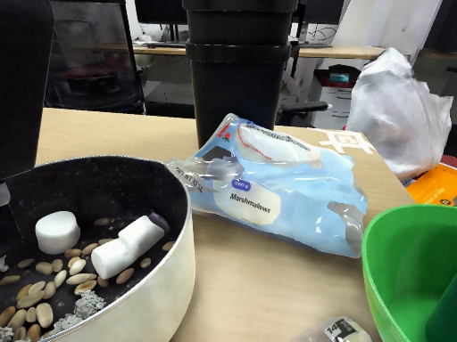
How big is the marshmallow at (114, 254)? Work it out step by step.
Real span ≈ 3.1 cm
Edges: (94, 268), (127, 247)
Apparent span = √((127 − 94)² + (268 − 247)²) = 39 px
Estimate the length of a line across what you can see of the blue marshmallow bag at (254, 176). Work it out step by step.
Real span ≈ 18.3 cm
Edges: (189, 155), (365, 212)
Apparent span = √((365 − 189)² + (212 − 155)²) = 185 px
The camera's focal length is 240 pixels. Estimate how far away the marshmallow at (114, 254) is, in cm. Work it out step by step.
Depth = focal length × real span / apparent span = 240 × 3.1 / 39 = 19.1 cm
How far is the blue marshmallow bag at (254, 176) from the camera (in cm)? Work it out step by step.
Depth = focal length × real span / apparent span = 240 × 18.3 / 185 = 23.7 cm
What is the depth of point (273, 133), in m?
0.271
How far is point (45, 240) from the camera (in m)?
0.205
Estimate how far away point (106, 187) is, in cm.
23.9
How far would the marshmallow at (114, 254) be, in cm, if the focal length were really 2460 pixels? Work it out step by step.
Depth = focal length × real span / apparent span = 2460 × 3.1 / 39 = 195.5 cm
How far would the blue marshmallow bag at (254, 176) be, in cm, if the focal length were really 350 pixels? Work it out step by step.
Depth = focal length × real span / apparent span = 350 × 18.3 / 185 = 34.6 cm
